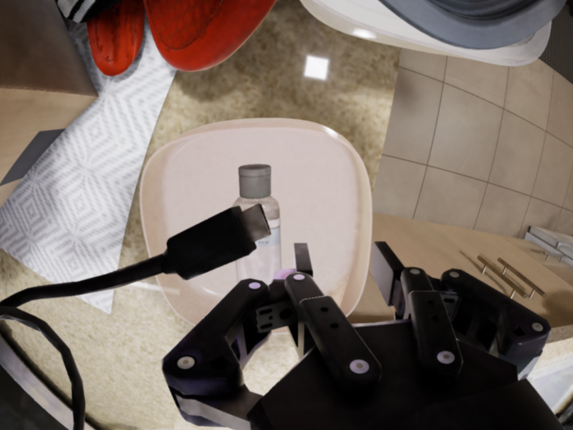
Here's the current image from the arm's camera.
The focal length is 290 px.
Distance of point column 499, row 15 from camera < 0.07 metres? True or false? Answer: False
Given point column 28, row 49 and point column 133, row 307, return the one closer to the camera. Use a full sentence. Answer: Depth-wise, of point column 28, row 49 and point column 133, row 307, the nearer is point column 28, row 49.
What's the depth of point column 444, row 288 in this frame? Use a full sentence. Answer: Judging by eye, point column 444, row 288 is 0.114 metres from the camera.
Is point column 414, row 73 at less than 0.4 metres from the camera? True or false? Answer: False
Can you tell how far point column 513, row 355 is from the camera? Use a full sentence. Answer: The camera depth at point column 513, row 355 is 0.072 metres.
